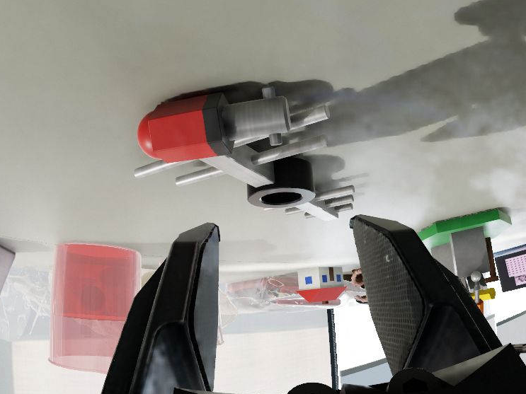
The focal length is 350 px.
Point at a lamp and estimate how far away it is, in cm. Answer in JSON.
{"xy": [221, 126], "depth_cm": 8.2}
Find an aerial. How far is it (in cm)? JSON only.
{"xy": [286, 173], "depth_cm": 12.3}
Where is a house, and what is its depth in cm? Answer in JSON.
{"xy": [322, 291], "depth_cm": 50.9}
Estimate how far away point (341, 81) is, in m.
0.09
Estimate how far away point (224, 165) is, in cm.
10.4
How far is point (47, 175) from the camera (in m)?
0.13
